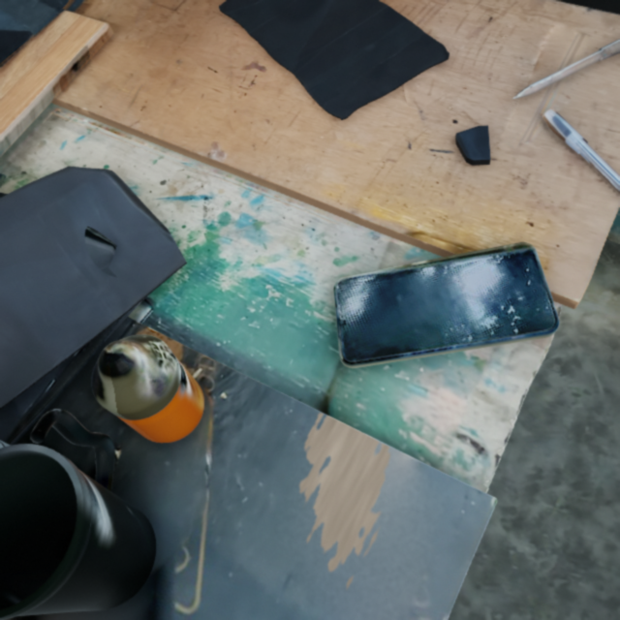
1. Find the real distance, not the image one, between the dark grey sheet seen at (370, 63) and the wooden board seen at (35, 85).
It's about 34.9 centimetres.
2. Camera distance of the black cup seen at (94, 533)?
The black cup seen at (94, 533) sits about 31.6 centimetres away.
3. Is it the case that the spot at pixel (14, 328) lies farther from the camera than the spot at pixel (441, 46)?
nope
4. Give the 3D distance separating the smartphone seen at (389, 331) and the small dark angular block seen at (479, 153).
My estimate is 18.4 centimetres.
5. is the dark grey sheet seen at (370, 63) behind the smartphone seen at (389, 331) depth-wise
yep
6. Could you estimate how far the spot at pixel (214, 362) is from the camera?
That's 47.1 centimetres.
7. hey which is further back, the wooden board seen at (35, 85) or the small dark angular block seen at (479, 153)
Farther: the wooden board
